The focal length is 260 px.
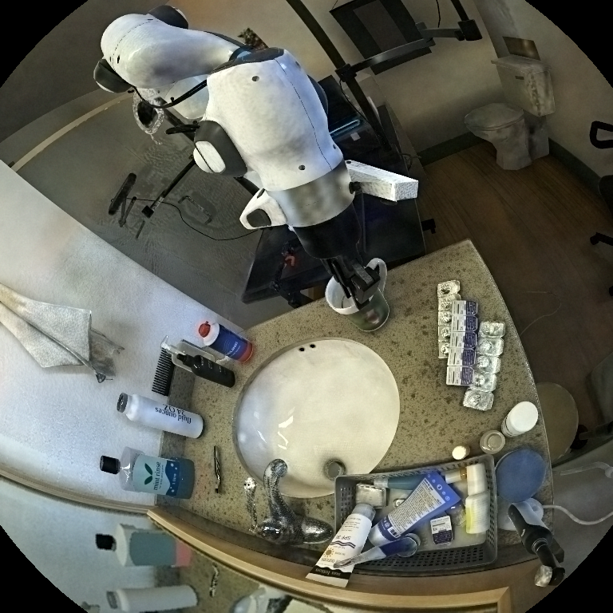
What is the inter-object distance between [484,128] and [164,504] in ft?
8.045

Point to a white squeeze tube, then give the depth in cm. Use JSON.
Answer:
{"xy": [347, 546], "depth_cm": 23.7}

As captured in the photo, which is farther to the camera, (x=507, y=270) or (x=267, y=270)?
(x=507, y=270)

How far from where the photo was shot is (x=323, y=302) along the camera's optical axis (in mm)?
615

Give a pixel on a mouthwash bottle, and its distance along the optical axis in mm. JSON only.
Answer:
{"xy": [144, 468], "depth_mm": 466}

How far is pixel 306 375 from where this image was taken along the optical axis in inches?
26.04

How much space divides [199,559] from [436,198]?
2248mm

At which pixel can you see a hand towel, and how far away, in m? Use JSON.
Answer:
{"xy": [49, 329], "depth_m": 0.401}

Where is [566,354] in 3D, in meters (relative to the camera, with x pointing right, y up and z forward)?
(1.217, -0.226, 0.762)

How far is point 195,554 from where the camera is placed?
26.0 centimetres

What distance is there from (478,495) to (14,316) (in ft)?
3.084

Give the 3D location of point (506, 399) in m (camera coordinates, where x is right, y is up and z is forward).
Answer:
(0.296, -0.138, 0.286)

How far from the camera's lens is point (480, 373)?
1.072 ft

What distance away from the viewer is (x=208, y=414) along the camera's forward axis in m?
0.665

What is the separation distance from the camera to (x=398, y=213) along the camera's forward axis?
0.612 m

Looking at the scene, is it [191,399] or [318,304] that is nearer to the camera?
[318,304]

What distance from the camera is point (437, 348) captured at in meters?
0.398

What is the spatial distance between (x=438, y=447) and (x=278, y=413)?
0.450 meters

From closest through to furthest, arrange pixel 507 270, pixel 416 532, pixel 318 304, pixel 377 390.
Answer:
pixel 416 532
pixel 377 390
pixel 318 304
pixel 507 270

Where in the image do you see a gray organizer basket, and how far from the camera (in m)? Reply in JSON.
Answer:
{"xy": [464, 542], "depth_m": 0.206}

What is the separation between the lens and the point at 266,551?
0.987 feet
